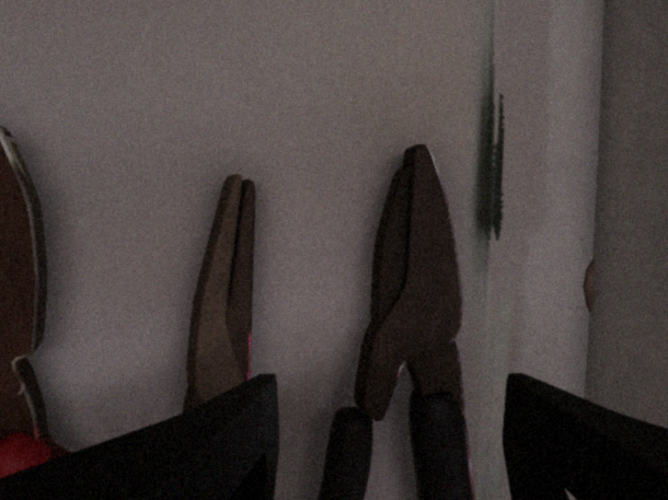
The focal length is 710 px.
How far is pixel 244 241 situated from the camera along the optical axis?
0.185 metres

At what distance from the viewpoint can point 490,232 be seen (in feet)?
0.699

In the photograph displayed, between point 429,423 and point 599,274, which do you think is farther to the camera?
point 599,274

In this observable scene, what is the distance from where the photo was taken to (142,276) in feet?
0.628

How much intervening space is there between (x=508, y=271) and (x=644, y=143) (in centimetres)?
5.4

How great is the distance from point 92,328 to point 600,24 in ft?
0.569

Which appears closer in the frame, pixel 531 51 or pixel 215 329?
pixel 215 329

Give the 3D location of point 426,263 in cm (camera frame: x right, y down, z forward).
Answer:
(2.5, 0.4, 19.1)

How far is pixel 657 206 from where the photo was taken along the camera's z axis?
0.196 meters

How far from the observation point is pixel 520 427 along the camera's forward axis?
109 mm

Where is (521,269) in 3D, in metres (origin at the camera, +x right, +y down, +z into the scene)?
(0.058, 0.006, 0.216)

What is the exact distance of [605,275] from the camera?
21.5 centimetres

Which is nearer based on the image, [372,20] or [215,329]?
[215,329]

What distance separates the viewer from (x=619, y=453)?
0.232ft

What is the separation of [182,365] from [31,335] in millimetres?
41

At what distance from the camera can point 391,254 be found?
192 millimetres

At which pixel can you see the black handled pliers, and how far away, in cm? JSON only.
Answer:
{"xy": [417, 304], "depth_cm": 19.1}

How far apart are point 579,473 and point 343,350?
0.125 m
